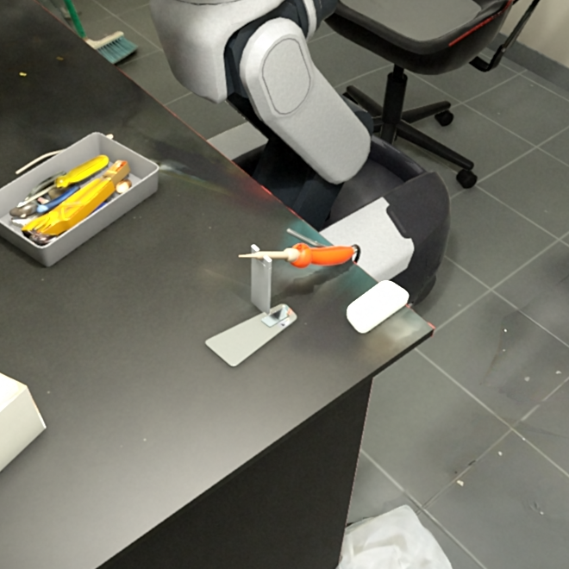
> How much extra depth does the surface at (464, 303) have over the soldering iron stand at (256, 332) in m?
1.12 m
> The soldering iron stand at (256, 332) from the yellow screwdriver at (84, 171), distance in m?
0.36 m
> From the camera's point of view, is the yellow screwdriver at (84, 171) or the office chair at (407, 1) farther away?
the office chair
